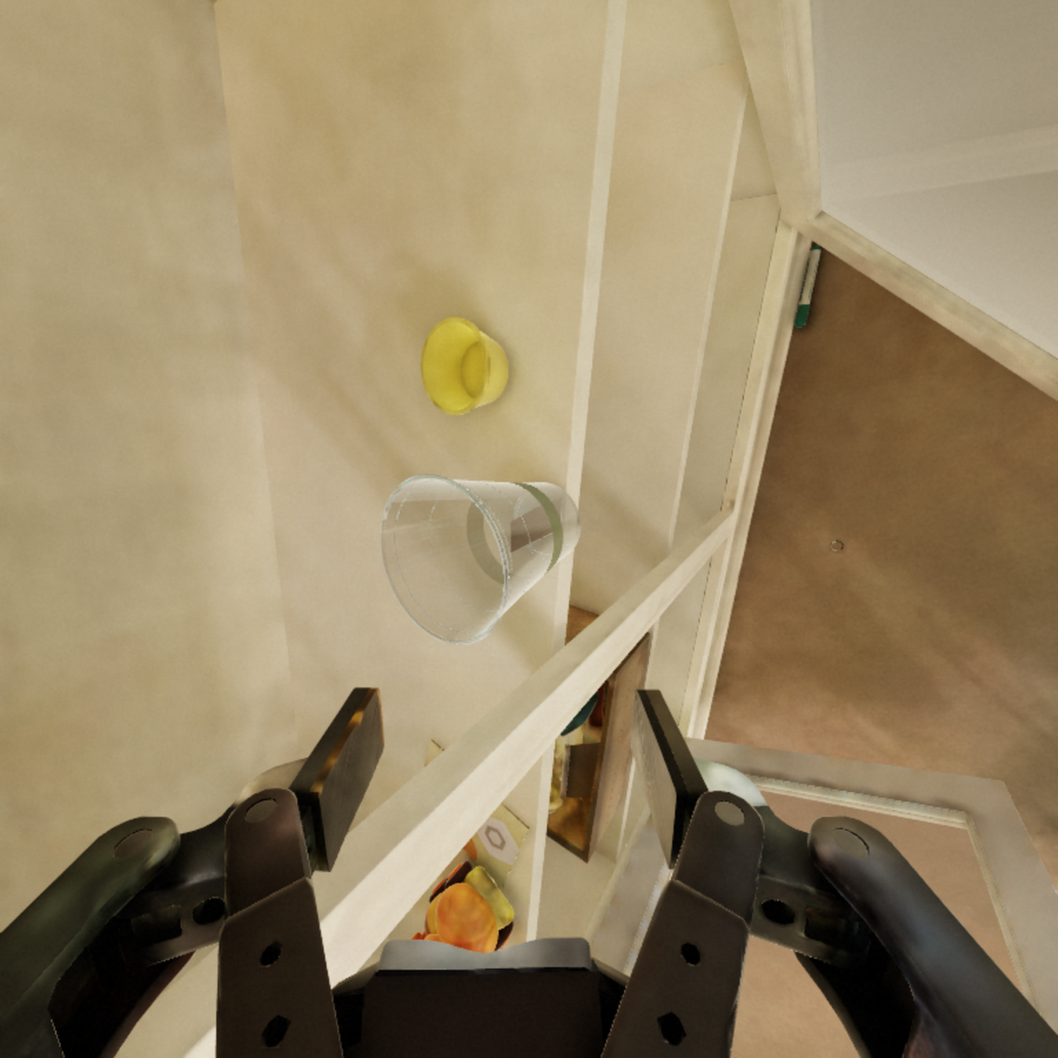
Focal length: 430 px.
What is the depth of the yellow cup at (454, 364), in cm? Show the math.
Real size ≈ 6.0 cm
Opposite edges: (424, 341), (497, 398)
Size in the image = √((497 - 424)² + (398 - 341)²) = 93 px
Depth = focal length × real size / size in the image = 430 × 6.0 / 93 = 27.7 cm
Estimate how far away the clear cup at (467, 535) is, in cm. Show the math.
Real size ≈ 9.9 cm
Opposite edges: (399, 605), (520, 482)
Size in the image = √((520 - 399)² + (605 - 482)²) = 173 px
Depth = focal length × real size / size in the image = 430 × 9.9 / 173 = 24.6 cm
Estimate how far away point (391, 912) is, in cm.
18.5
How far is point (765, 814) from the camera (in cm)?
8.8
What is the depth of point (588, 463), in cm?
59.1
